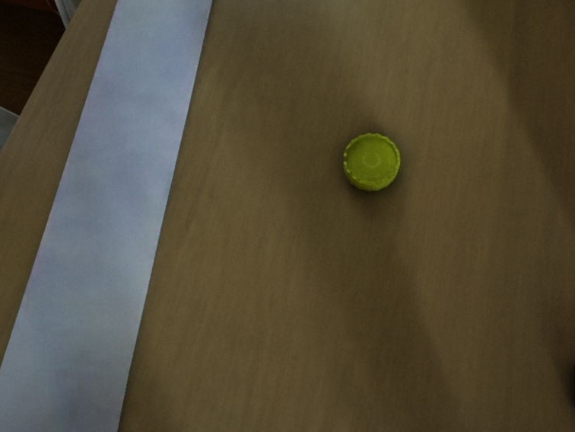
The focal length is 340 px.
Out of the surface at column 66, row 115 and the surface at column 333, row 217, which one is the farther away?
The surface at column 66, row 115
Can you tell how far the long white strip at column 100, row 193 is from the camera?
Approx. 225 mm
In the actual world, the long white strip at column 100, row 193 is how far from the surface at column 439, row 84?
Approx. 222 mm
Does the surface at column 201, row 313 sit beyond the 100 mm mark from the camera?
Yes
